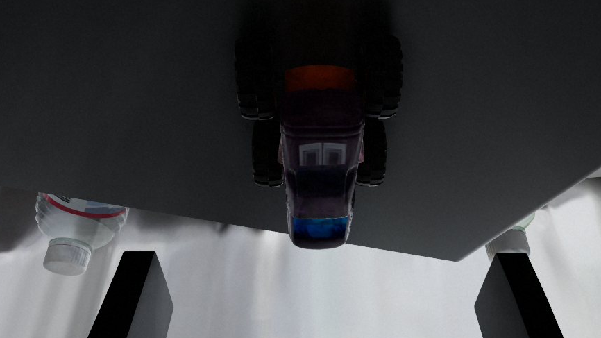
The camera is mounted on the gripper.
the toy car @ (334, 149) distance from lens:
14.0 cm
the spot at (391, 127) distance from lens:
19.3 cm
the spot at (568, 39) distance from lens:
15.6 cm
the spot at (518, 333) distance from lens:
8.7 cm
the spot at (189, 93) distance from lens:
17.8 cm
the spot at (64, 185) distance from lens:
22.9 cm
